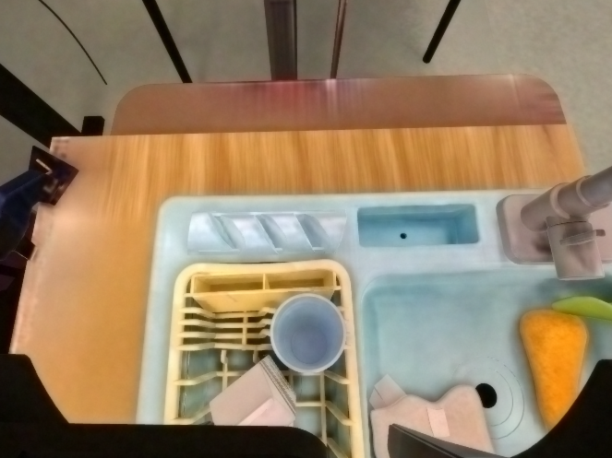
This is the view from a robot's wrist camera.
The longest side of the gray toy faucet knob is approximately 3.7 centimeters.
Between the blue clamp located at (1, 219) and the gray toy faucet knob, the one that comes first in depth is the gray toy faucet knob.
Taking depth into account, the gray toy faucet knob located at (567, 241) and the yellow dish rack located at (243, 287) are 23.6 centimeters apart.
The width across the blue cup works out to 4.8 centimeters.
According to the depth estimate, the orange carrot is 27.9 centimeters from the camera.
